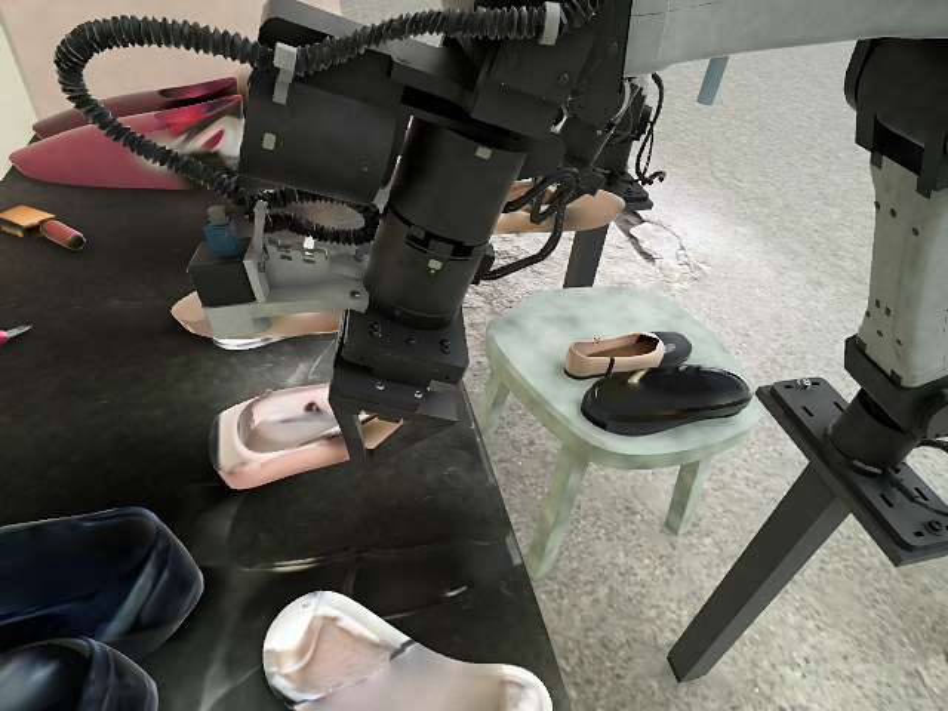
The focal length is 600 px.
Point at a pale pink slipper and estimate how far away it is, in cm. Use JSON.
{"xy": [251, 428], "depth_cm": 54.4}
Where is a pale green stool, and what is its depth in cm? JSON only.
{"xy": [522, 369], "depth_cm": 87.6}
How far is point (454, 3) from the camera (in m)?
0.245
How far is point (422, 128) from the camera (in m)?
0.265
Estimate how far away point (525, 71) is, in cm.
22.3
